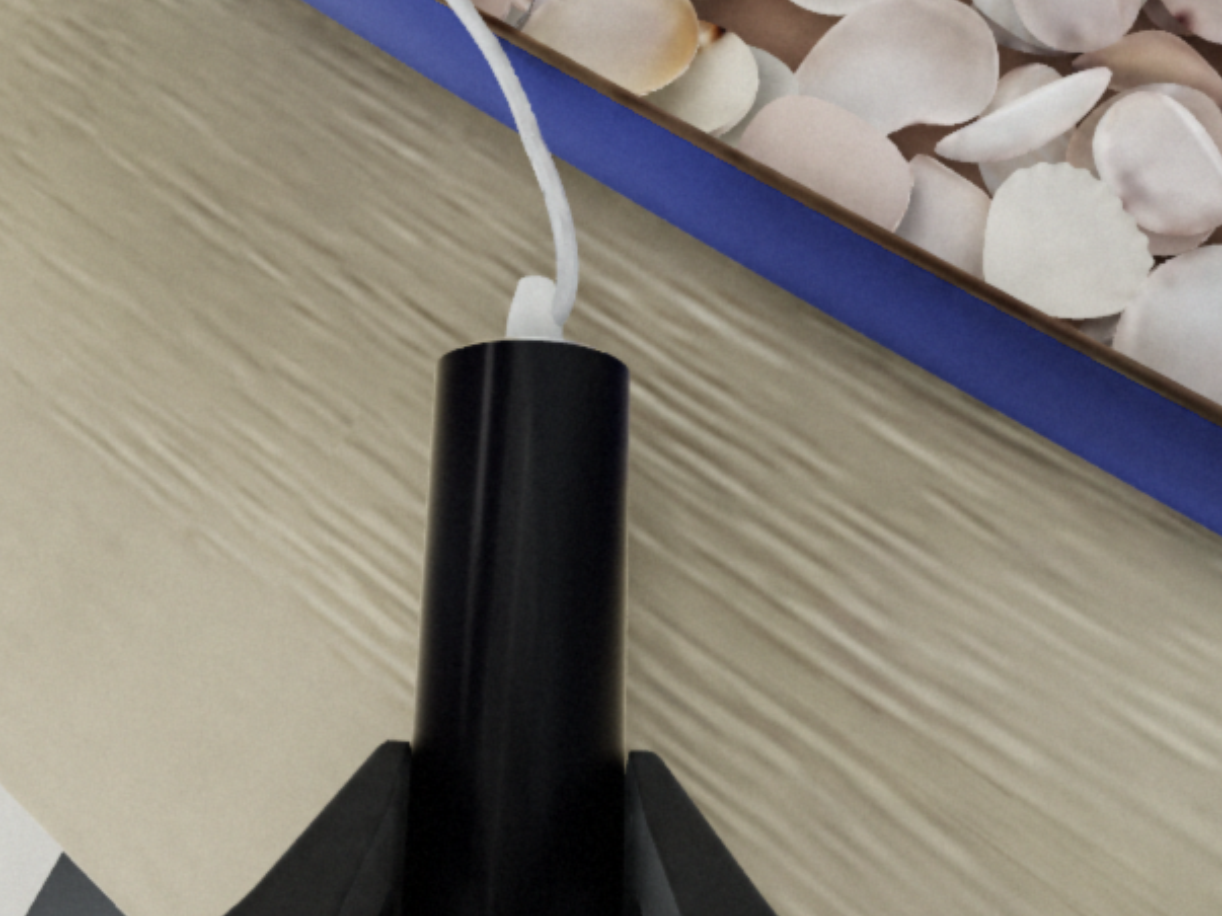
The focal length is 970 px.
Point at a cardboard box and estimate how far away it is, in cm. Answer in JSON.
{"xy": [1190, 444], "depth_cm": 12.1}
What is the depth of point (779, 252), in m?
0.150
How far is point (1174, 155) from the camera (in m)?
0.141
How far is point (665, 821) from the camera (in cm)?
8.7
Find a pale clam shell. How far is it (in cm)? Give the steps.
Pixel: (1158, 132)
Edges: (1117, 101), (1204, 230)
Apparent size = √((1204 − 1117)² + (230 − 101)²) = 156 px
Real size ≈ 2.3 cm
Depth = focal length × real size ÷ apparent size = 970 × 2.3 ÷ 156 = 14.3 cm
